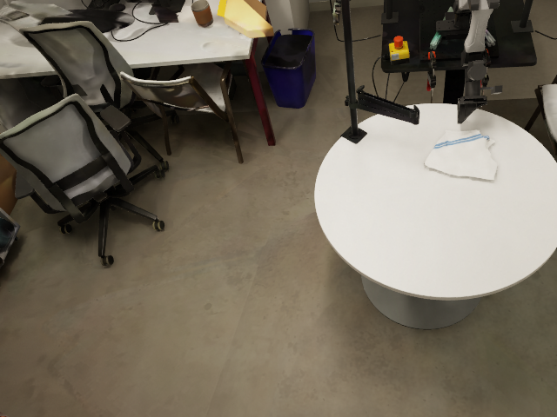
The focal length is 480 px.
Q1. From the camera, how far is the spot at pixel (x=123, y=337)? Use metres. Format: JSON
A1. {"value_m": 2.45}

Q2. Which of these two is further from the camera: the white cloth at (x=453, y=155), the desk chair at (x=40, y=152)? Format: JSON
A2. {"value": "desk chair"}

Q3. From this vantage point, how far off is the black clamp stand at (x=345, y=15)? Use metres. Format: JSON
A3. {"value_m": 1.55}

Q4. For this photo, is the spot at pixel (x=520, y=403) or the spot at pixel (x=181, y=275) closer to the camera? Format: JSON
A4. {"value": "spot at pixel (x=520, y=403)"}

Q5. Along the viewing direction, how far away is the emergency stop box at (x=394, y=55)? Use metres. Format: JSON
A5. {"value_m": 1.97}

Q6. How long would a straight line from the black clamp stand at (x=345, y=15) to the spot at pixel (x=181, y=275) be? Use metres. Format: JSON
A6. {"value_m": 1.63}

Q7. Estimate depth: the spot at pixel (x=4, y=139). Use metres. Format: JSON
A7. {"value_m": 2.01}

